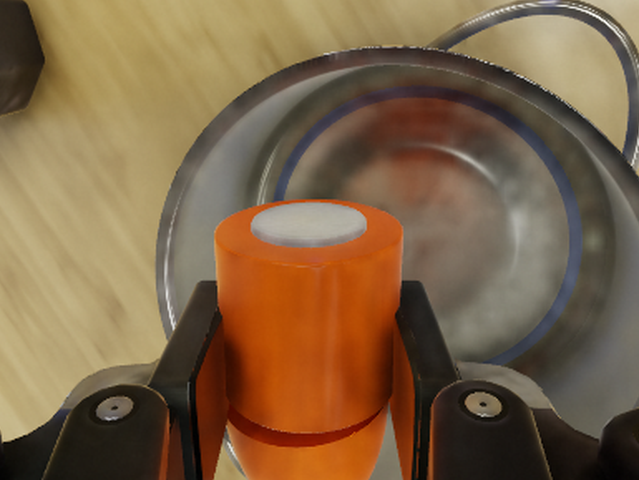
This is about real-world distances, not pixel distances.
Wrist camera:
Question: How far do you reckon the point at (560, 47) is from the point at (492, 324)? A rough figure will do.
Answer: ~9 cm

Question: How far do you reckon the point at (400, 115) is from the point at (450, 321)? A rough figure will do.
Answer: ~7 cm

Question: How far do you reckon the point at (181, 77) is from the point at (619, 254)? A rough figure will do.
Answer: ~15 cm

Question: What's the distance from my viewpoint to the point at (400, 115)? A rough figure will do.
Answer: It's 17 cm away.

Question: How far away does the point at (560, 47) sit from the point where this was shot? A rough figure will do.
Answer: About 15 cm.

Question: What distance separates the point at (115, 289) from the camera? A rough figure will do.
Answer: 23 cm.

